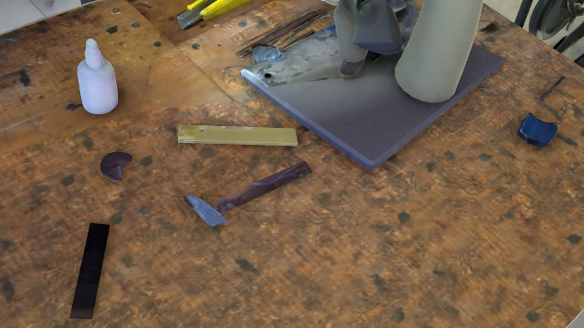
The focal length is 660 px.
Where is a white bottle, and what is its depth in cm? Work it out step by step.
Pixel: (89, 79)
Opposite edges: (79, 88), (116, 83)
Apparent span = √((116 − 79)² + (88 − 83)²) = 37 px
True span ≈ 3.2 cm
Depth = focal length × true span ÷ apparent span = 660 × 3.2 ÷ 37 = 57.1 cm
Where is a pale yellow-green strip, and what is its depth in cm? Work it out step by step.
Pixel: (232, 135)
Opposite edges: (176, 133), (296, 137)
Apparent span = √((296 − 176)² + (137 − 133)²) = 120 px
True span ≈ 10.6 cm
Depth = focal length × true span ÷ apparent span = 660 × 10.6 ÷ 120 = 58.3 cm
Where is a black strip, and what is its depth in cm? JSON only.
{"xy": [87, 272], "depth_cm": 48.7}
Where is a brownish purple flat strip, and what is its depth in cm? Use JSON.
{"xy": [287, 176], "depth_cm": 56.9}
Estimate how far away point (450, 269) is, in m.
0.530
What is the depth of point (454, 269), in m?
0.530
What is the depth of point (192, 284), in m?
0.494
